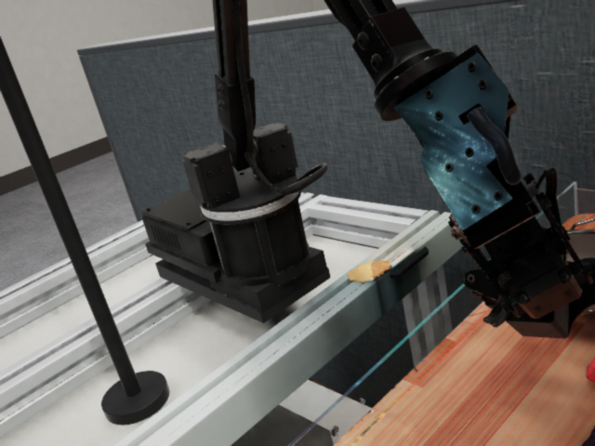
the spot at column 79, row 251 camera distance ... 48 cm
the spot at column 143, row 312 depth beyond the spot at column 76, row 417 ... 8 cm
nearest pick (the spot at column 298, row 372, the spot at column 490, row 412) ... The spot at column 490, row 412
